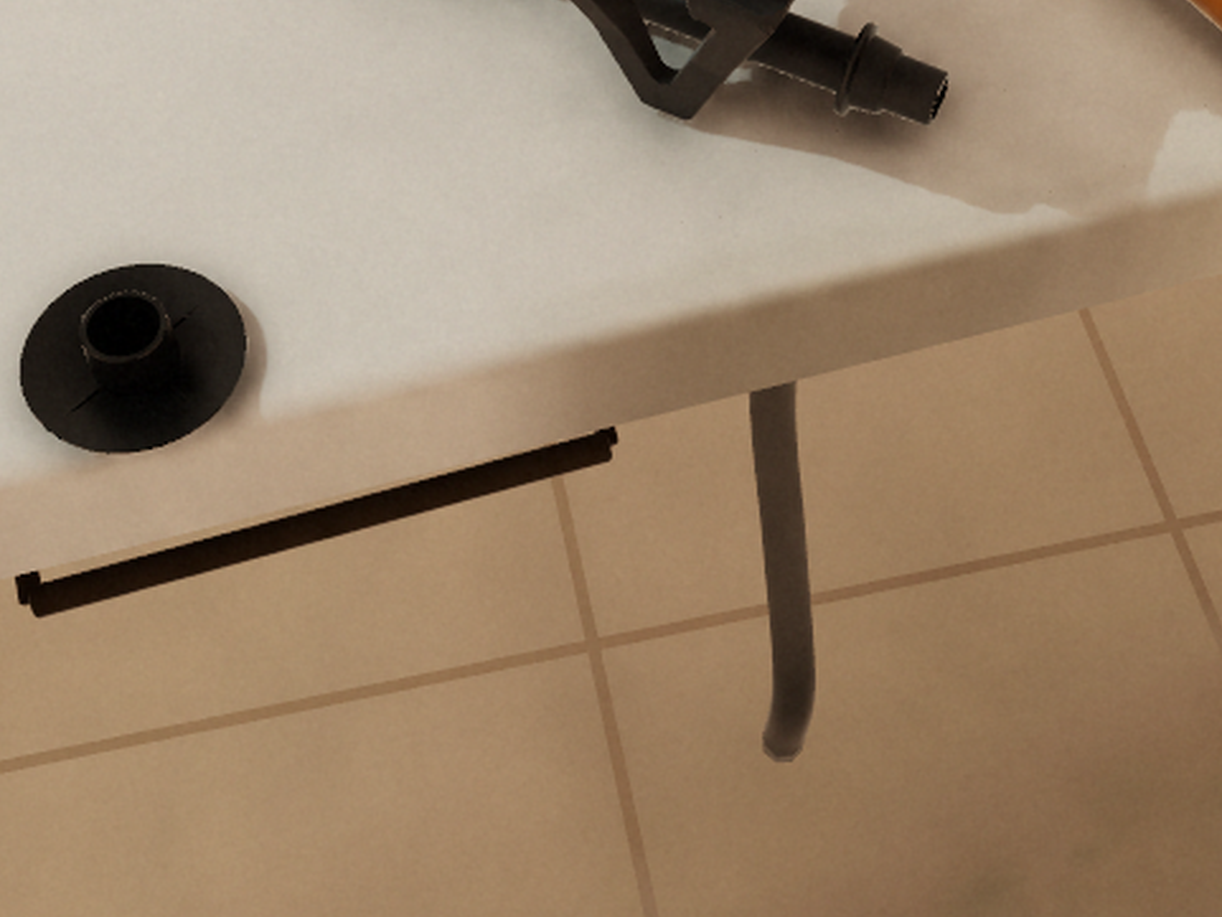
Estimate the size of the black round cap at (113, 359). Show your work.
True span ≈ 5.1 cm
Edges: (20, 359), (246, 359)
Apparent span = 246 - 20 = 226 px
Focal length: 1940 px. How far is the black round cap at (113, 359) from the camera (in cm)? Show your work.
Distance = focal length × true span / apparent span = 1940 × 5.1 / 226 = 43.8 cm
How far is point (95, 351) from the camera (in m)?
0.430
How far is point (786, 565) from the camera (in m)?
1.022
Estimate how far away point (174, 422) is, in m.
0.434
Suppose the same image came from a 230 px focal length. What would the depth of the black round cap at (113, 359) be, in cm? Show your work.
Distance = focal length × true span / apparent span = 230 × 5.1 / 226 = 5.2 cm
